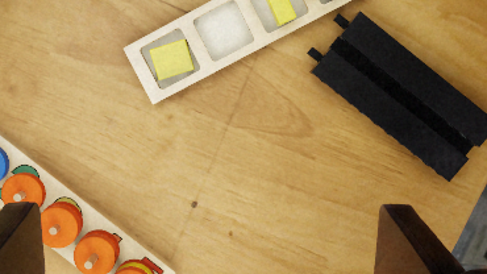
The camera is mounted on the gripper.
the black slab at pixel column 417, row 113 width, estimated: 6.4 cm
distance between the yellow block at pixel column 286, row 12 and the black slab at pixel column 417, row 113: 14.4 cm
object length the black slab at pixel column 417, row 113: 15.0 cm
